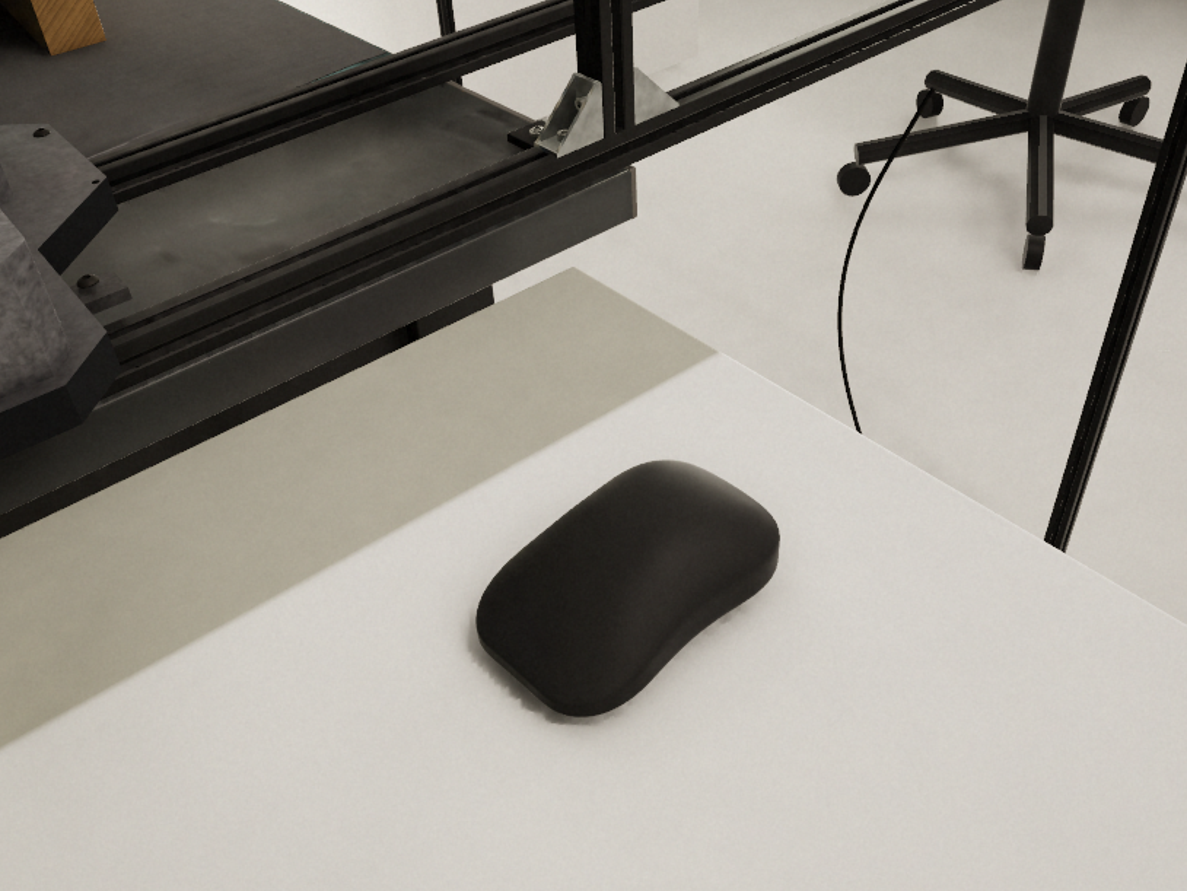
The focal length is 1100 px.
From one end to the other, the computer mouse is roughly 3.6 in.
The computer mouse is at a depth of 12.5 in.
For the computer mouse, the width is 2.1 in.
